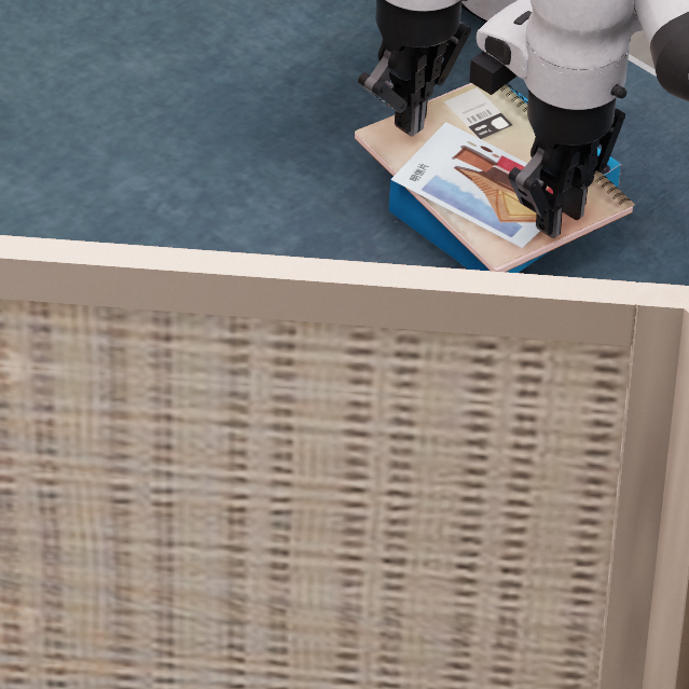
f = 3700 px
Between the white picture card located at (469, 183) and the spot at (167, 345), the lens is nearest to the spot at (167, 345).
Of the pair the spot at (133, 253) and the spot at (606, 70), the one farther out is the spot at (606, 70).
The depth of the spot at (193, 528) is two hundred nine centimetres.
The vector from the spot at (608, 526) to the white picture card located at (469, 183) has a length of one hundred twenty-eight centimetres.
Taking depth into account, the spot at (311, 573) and the spot at (606, 70) are one hundred eight centimetres apart.
The segment joining the spot at (193, 528) and the spot at (94, 550) has a length of six centimetres.
The depth of the spot at (94, 550) is two hundred eleven centimetres.
